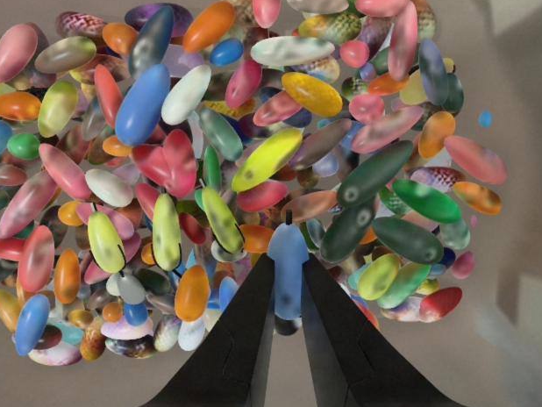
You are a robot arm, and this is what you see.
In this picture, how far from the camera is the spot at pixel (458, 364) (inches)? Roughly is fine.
7

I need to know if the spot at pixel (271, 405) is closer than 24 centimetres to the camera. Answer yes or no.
yes

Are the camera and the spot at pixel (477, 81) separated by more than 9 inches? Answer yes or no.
no

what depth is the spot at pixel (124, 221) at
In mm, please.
160

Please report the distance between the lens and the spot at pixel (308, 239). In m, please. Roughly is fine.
0.18

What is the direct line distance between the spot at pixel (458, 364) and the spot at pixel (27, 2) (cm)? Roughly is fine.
26

